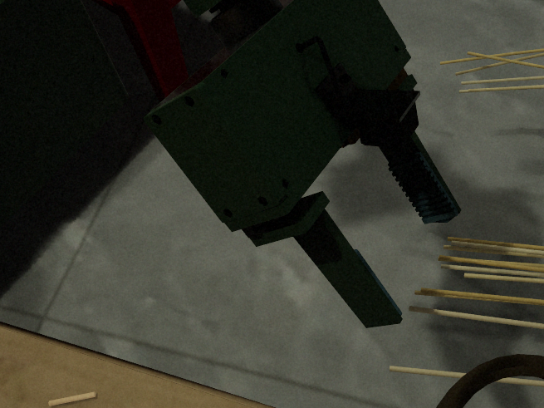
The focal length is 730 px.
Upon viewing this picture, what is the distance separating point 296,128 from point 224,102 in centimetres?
4.3

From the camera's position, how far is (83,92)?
2.417 ft

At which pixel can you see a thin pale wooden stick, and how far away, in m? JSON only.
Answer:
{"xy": [399, 369], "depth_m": 0.451}

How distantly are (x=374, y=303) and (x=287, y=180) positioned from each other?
0.090m

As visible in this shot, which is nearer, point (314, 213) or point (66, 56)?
point (314, 213)

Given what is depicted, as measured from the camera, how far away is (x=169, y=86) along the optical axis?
2.648 feet

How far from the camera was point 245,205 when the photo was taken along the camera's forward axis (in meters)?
0.340

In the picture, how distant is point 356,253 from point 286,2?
0.135 metres

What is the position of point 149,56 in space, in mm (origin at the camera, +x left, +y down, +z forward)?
(130, -156, 776)

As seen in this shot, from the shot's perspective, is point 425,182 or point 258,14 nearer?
point 258,14

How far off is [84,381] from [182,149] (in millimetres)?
147

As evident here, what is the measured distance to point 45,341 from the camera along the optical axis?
0.224 m

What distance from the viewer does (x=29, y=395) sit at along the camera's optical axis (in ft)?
0.705

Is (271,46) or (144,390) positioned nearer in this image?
(144,390)

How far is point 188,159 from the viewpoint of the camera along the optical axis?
0.341 m

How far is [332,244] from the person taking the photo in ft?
1.194

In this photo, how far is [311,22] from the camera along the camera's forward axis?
37.1 centimetres

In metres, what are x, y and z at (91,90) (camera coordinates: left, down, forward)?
(0.184, -0.116, 0.744)
